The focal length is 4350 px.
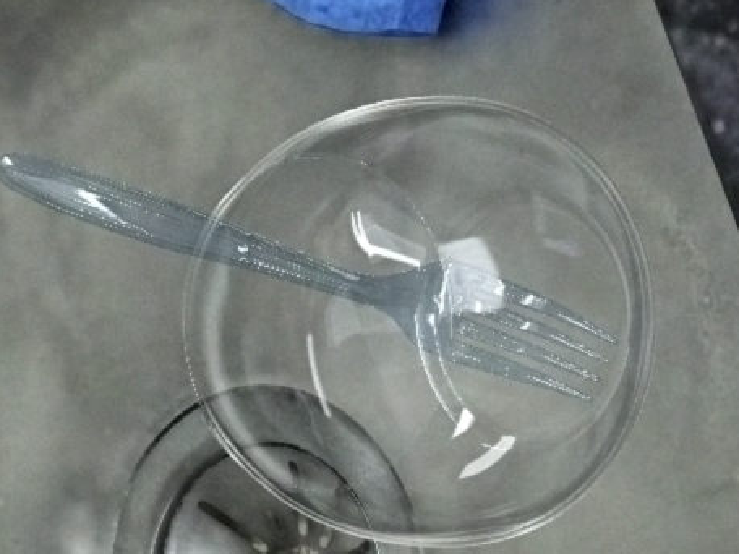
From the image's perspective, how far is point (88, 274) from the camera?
129.6cm

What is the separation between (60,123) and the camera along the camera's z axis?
4.266ft

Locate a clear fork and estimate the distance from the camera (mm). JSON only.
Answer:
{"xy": [418, 297], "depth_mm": 1171}

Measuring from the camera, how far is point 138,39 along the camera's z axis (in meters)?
1.285

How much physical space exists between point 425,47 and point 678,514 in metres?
0.154

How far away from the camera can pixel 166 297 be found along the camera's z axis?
128.4 cm

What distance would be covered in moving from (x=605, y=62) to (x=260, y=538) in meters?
0.190

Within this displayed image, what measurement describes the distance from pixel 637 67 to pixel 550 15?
0.033 m

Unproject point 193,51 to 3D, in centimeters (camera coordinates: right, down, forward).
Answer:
(-5.2, -6.6, 127.5)

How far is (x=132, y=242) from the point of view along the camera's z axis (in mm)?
1290

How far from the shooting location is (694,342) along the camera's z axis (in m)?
1.170

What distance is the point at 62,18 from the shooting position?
1.300 meters

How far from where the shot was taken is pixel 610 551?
1.185 meters

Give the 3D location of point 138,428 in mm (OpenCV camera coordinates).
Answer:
(-68, 45, 1287)
